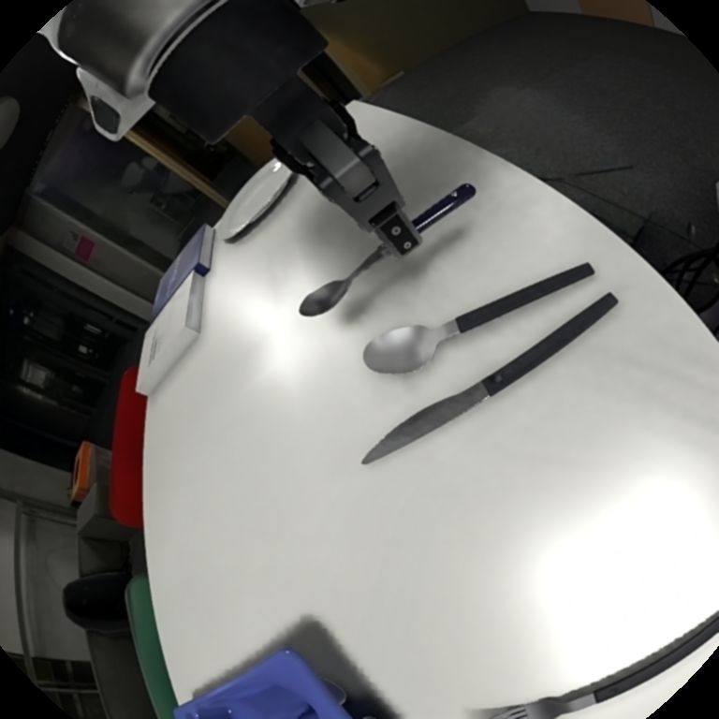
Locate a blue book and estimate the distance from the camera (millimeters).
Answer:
[198,256], 602 millimeters

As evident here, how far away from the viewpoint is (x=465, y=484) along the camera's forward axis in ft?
0.60

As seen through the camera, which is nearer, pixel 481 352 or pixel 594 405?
pixel 594 405

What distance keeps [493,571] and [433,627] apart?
5.7cm

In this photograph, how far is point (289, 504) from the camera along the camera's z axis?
25.8 cm

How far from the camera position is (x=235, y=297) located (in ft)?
1.56

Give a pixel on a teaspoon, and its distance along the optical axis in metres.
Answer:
(331, 293), 0.225 metres

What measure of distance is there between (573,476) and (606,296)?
11.8 centimetres

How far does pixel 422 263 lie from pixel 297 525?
257mm

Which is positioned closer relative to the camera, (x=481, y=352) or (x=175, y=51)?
(x=175, y=51)

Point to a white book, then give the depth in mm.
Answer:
(183, 307), 534 mm

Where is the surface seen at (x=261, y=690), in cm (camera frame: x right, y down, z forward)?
(-9.7, 32.8, 17.9)

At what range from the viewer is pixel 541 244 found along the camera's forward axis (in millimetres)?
209

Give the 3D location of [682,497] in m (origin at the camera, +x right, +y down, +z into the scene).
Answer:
(0.180, 0.077, 0.098)

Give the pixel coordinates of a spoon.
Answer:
[381, 353]

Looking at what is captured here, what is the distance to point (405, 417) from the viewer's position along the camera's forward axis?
22.7 centimetres

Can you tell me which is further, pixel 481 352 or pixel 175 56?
pixel 481 352

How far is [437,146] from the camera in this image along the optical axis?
0.33 m

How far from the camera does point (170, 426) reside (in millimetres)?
461

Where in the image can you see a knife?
(415, 428)

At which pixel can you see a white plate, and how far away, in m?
(249,200), 0.644 m

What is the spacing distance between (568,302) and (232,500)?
0.36 metres

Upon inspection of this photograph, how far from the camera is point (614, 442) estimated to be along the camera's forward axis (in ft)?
0.45
